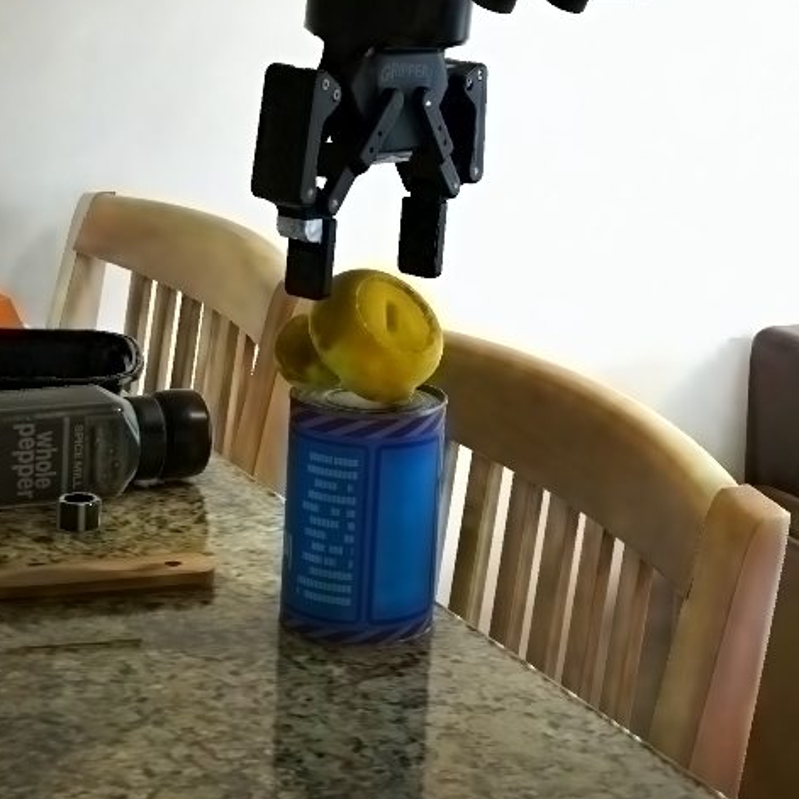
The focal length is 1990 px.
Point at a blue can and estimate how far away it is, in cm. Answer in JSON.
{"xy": [368, 496], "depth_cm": 91.4}
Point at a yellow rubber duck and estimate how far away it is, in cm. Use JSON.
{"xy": [331, 345], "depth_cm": 90.5}
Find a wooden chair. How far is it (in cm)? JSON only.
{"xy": [665, 528], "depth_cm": 102.3}
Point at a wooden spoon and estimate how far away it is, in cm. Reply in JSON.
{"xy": [90, 586], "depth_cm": 96.5}
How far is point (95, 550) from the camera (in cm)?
103.9
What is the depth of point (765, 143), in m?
2.237
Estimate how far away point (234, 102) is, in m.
1.891
